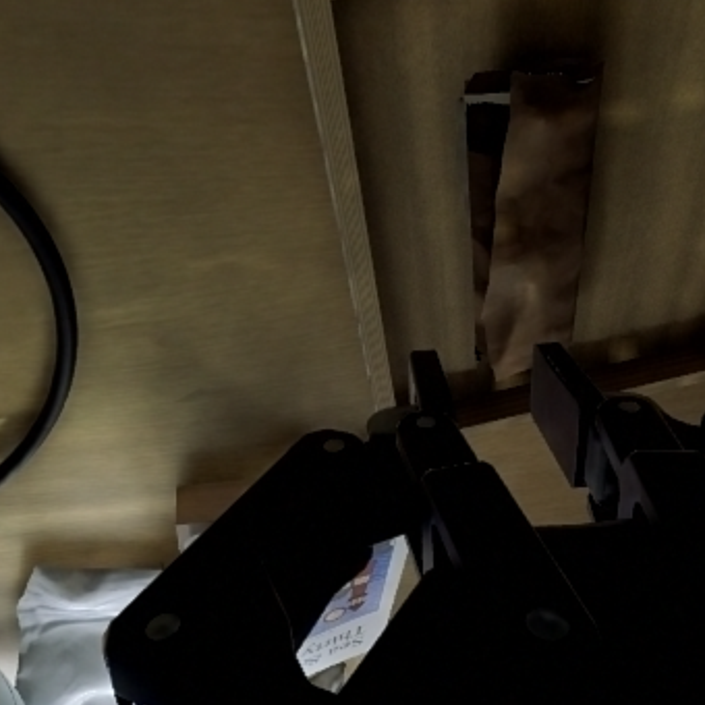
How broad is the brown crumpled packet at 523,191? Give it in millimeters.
Approximately 42 millimeters.
